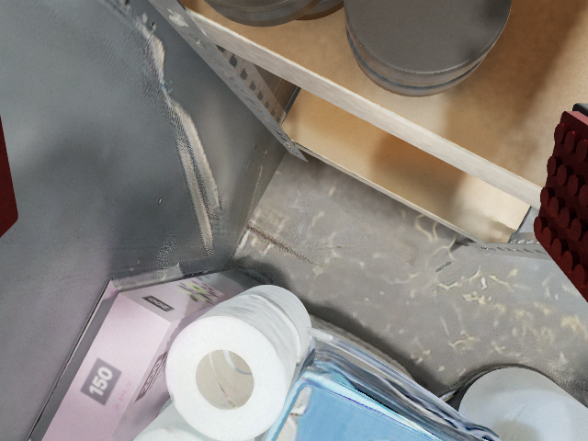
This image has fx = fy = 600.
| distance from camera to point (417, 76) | 282 mm |
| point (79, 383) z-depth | 523 mm |
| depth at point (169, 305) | 563 mm |
